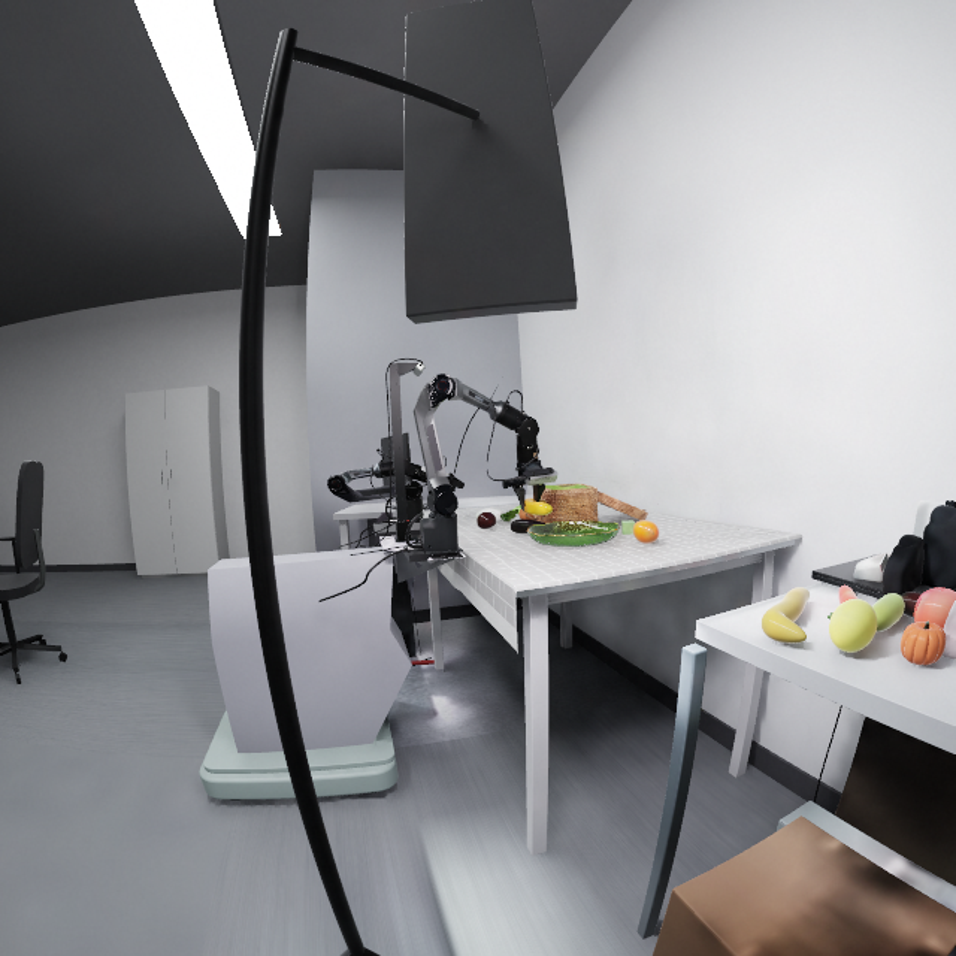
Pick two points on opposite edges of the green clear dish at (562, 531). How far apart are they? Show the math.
Physical size ≈ 22.6 cm
Edge pixels: (527, 533), (618, 533)
Size in pixels = 618 − 527 = 91 px
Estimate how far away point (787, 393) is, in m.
1.09
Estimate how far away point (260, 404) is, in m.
0.34
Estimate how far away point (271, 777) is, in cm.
113.7
